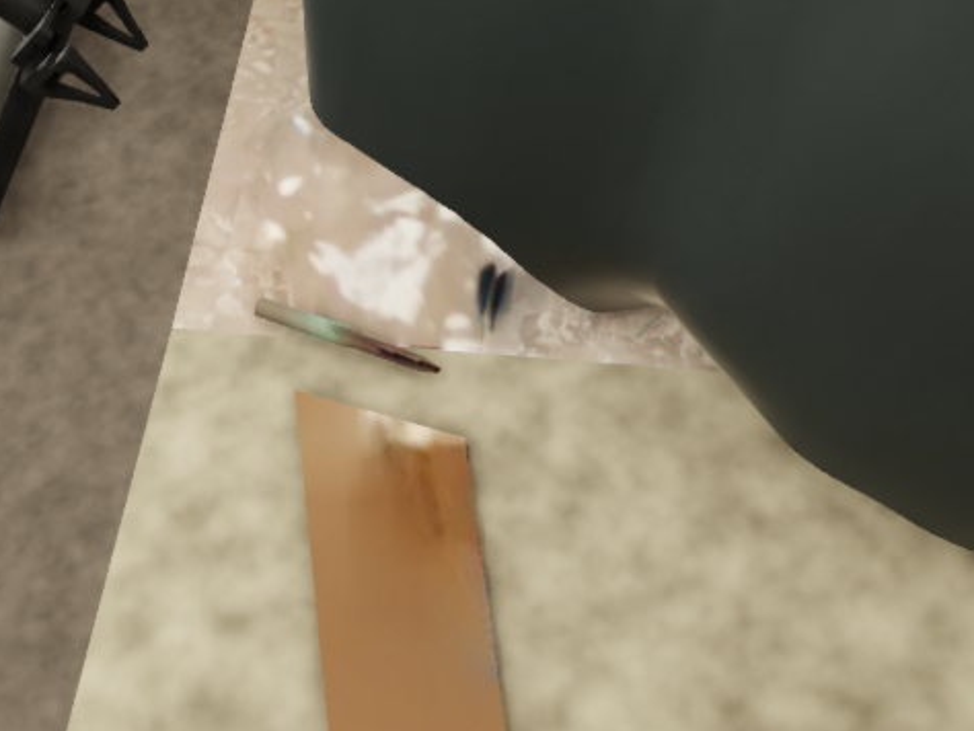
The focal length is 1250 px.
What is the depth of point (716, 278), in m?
0.63
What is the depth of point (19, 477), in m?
1.58
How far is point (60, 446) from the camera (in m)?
1.60
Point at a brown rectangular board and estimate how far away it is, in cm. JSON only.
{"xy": [403, 565], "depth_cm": 70.1}
